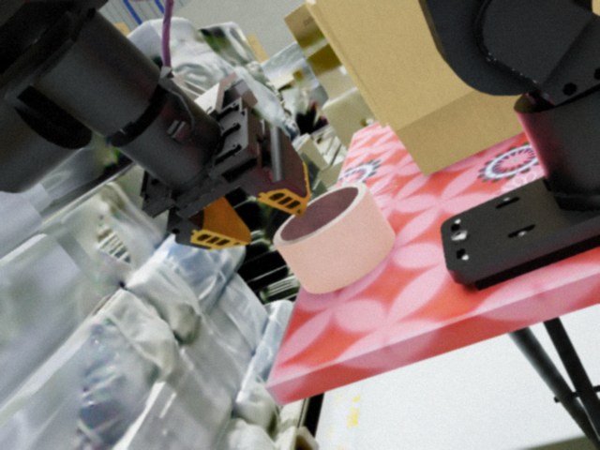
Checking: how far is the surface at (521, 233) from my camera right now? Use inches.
around 10.4 in
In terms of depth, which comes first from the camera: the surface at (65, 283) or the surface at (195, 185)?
the surface at (195, 185)
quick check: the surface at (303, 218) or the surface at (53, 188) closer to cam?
the surface at (303, 218)
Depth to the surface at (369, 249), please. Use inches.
around 14.6 in
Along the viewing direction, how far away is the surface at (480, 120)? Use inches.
around 17.3 in
